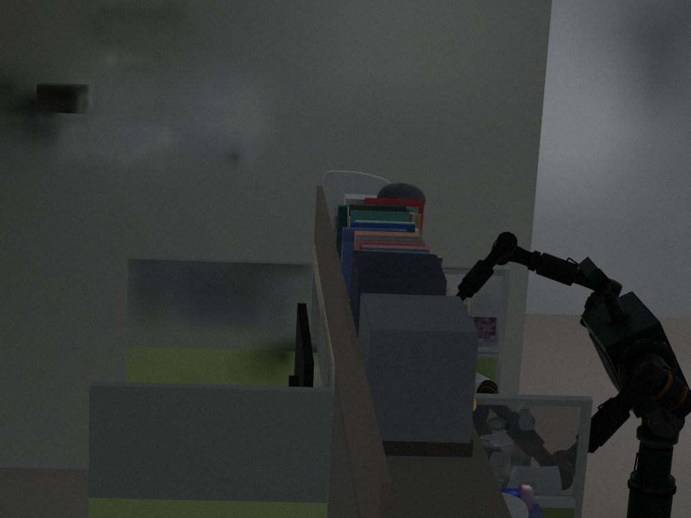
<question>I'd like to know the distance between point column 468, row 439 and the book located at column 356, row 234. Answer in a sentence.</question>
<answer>From point column 468, row 439 to the book located at column 356, row 234 it is 0.96 m.</answer>
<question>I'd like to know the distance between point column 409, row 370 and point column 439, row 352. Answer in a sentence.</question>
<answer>From point column 409, row 370 to point column 439, row 352 it is 0.07 m.</answer>
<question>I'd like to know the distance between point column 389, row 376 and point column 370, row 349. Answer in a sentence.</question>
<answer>From point column 389, row 376 to point column 370, row 349 it is 0.07 m.</answer>
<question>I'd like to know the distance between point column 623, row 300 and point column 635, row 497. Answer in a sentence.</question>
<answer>From point column 623, row 300 to point column 635, row 497 it is 0.59 m.</answer>
